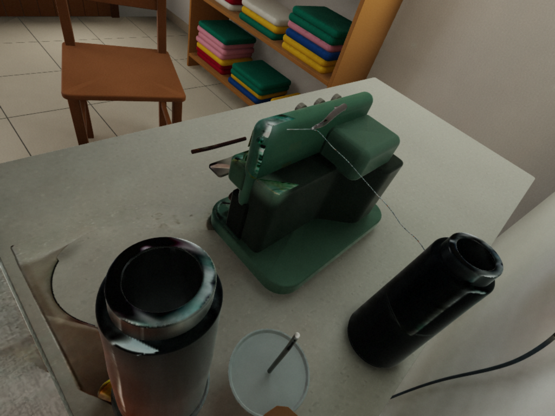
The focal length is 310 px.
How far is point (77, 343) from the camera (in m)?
0.311
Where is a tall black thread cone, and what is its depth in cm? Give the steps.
Pixel: (172, 368)
Edges: (97, 326), (218, 326)
Apparent span = 218 - 97 = 121 px
Actual span ≈ 5.4 cm
Depth = focal length * actual span / apparent span = 310 * 5.4 / 121 = 13.8 cm
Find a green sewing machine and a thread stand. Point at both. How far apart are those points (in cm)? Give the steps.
Green sewing machine: at (300, 228), depth ≈ 46.1 cm
Thread stand: at (270, 373), depth ≈ 30.2 cm
Difference in the image plane ≈ 13.6 cm
Depth difference = 46.1 - 30.2 = 15.9 cm
Total distance = sqrt(difference in the image plane^2 + depth difference^2) = sqrt(13.6^2 + 15.9^2) = 20.9 cm
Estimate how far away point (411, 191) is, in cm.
63.9
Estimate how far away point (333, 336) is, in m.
0.384
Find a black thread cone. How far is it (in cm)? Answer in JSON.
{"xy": [458, 287], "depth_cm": 25.7}
